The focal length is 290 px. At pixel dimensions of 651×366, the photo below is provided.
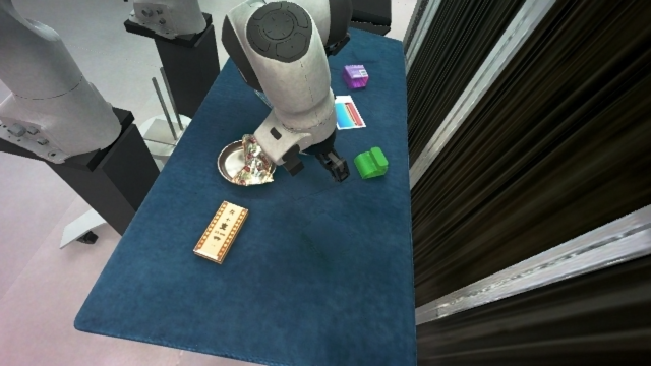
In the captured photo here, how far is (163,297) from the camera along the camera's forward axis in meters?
0.51

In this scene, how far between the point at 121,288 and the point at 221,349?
209 millimetres

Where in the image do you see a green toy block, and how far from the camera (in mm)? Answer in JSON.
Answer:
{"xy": [365, 165], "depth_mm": 731}

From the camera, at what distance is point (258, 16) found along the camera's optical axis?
29.6cm

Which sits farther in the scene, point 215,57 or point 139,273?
point 215,57

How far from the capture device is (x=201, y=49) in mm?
951

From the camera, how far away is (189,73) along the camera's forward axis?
1.00 m

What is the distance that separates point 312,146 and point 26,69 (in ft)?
1.56

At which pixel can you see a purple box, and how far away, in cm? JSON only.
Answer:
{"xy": [359, 79], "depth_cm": 91.1}

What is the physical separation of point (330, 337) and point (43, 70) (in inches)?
26.37

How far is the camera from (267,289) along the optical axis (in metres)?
0.55

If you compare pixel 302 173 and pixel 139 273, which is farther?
pixel 302 173

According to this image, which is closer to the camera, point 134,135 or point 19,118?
point 19,118

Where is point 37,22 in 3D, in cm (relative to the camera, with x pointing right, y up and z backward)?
(-47.7, 26.5, -47.4)

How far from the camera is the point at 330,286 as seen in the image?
573mm

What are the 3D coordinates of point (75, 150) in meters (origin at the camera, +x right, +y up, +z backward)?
(-0.522, 0.067, -0.598)

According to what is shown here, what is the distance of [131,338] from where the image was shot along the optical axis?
470 mm

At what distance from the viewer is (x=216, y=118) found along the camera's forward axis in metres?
0.76

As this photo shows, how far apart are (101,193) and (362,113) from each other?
2.441ft
